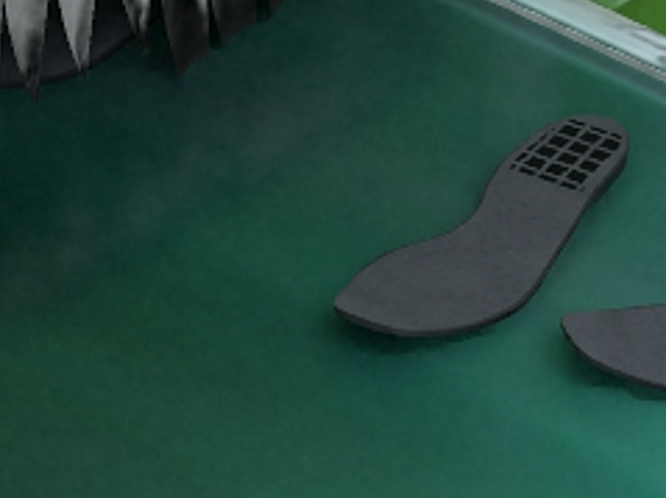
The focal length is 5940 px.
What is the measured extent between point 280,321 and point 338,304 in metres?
0.040

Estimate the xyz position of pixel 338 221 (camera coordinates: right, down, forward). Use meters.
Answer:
(0.003, -0.016, 3.356)

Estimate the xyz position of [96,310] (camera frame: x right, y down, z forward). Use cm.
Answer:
(-13.0, 3.4, 327.4)

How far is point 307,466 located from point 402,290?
16.5 centimetres

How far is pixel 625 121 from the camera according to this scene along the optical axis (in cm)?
345.5

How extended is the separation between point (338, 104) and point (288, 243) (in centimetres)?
15.0

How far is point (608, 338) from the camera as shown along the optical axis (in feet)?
10.633

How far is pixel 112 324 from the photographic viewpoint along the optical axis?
3264mm

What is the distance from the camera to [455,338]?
326.4 centimetres

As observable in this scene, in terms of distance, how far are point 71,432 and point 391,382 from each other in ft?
0.592

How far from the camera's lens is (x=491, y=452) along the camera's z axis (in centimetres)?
317.5

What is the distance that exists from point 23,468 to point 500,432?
258 mm

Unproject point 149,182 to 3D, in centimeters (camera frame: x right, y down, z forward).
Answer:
(-10.5, -3.8, 338.3)

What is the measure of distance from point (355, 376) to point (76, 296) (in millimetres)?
169

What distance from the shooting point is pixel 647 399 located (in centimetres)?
322.1

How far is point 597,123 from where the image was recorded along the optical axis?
342.9 cm

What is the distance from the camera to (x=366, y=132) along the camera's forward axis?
135.24 inches

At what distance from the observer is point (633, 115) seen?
3460mm
